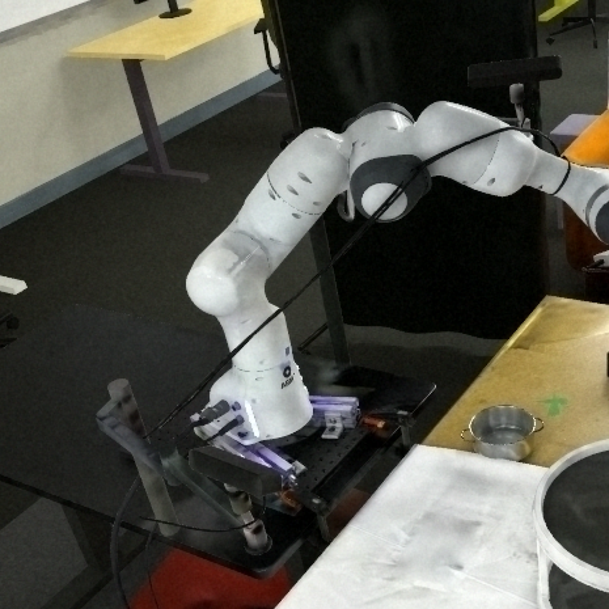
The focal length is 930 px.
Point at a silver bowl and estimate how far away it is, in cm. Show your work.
Position in the image: (500, 430)
Edge pixels: (472, 417), (533, 447)
Size in the image = sqrt((533 - 472)^2 + (447 - 417)^2) = 68 px
Real size ≈ 12.6 cm
Depth = focal length * real size / size in the image = 930 * 12.6 / 68 = 172.3 cm
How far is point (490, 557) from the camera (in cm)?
151.3
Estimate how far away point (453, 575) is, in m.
1.490
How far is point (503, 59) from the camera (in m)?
2.737
